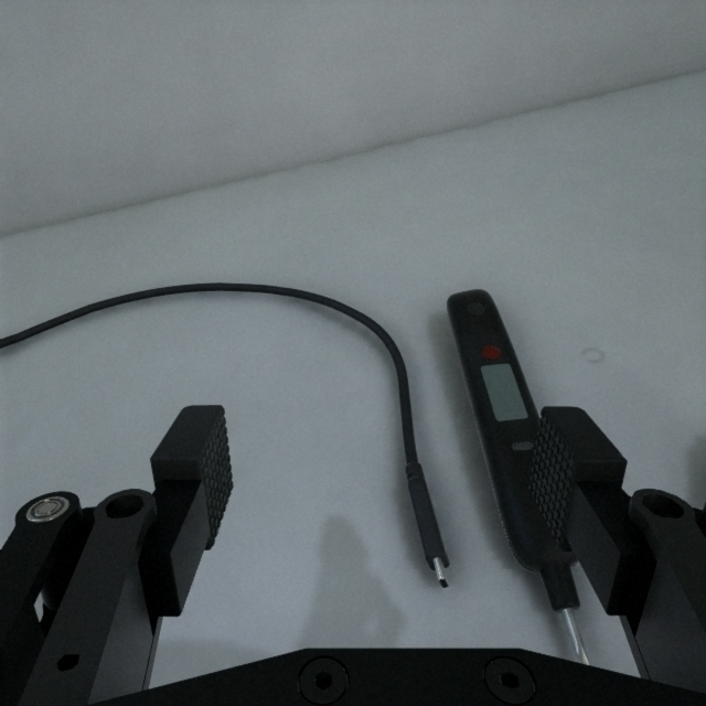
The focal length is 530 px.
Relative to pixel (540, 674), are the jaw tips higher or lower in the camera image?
In the camera image, the jaw tips appear higher than pixel (540, 674).

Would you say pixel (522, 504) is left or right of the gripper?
I'm going with right.

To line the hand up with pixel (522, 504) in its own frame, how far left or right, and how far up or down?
The gripper should go 2.0 in right and 2.2 in down.

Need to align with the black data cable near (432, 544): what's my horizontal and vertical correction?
That's 0.8 in right and 2.6 in down.

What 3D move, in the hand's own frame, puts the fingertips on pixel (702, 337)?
In gripper coordinates, the offset from the fingertips to pixel (702, 337) is 6.1 in right, 1.3 in down and 5.6 in forward.

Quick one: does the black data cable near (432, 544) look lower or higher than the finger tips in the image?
The black data cable near (432, 544) is lower in the image.

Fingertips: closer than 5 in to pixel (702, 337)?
No

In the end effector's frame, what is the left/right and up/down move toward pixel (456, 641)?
Go 1.0 in right and 3.5 in down.

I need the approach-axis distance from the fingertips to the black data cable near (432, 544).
Still 1.9 in.

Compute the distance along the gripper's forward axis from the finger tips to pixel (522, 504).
Approx. 2.2 in.

